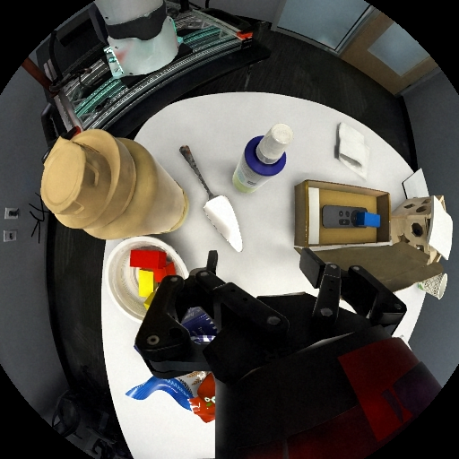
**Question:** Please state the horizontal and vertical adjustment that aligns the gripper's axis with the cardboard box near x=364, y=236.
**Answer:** Right by 12.0 inches, down by 2.0 inches.

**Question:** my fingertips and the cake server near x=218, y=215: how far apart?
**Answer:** Around 6.3 inches.

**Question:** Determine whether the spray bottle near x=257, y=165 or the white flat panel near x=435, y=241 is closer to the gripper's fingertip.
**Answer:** The spray bottle.

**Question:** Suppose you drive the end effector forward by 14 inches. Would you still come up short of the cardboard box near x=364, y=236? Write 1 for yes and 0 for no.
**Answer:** 0

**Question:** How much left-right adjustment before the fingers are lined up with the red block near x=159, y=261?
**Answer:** Left by 5.2 inches.

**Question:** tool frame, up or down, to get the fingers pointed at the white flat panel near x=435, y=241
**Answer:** Down.

